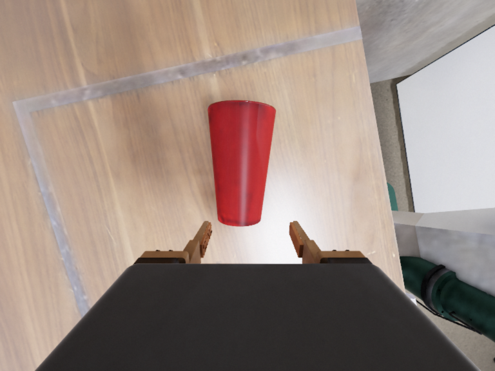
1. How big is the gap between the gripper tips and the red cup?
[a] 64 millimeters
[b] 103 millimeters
[a]
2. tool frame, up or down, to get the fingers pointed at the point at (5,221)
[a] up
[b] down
[b]
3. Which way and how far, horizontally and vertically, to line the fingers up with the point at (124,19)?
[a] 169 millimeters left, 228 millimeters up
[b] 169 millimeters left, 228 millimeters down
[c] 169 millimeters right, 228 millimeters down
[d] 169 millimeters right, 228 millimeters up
[a]
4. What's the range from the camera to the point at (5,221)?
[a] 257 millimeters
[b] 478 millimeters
[a]
